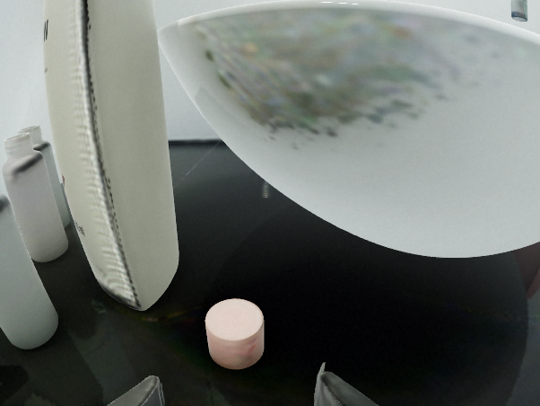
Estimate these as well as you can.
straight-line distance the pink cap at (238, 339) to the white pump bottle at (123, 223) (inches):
2.6
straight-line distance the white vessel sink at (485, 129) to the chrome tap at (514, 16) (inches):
10.5
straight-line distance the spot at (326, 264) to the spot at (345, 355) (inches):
2.7
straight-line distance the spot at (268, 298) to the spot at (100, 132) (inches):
4.4
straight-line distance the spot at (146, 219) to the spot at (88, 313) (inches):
2.5
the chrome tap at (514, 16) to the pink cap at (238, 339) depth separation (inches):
3.2
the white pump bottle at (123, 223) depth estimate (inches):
4.5
